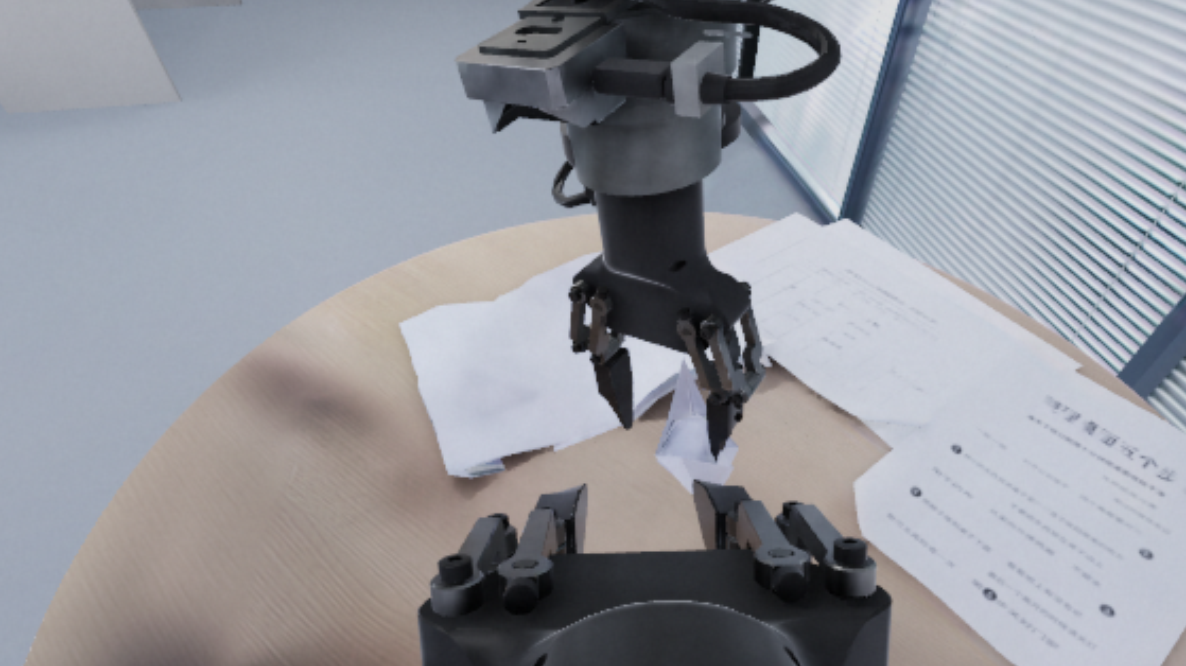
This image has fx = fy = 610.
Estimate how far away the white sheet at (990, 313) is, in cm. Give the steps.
Actual span: about 29.0 cm
Edges: (834, 222), (1081, 366)
Span in the image = sqrt((1081 - 834)^2 + (366 - 222)^2) = 286 px
Distance = focal length * actual span / span in the image = 610 * 29.0 / 286 = 61.9 cm
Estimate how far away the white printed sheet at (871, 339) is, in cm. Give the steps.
Actual span: about 28.6 cm
Edges: (715, 250), (963, 392)
Span in the image = sqrt((963 - 715)^2 + (392 - 250)^2) = 286 px
Distance = focal length * actual span / span in the image = 610 * 28.6 / 286 = 61.0 cm
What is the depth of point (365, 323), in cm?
58.0
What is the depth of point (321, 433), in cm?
48.9
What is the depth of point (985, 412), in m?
0.51
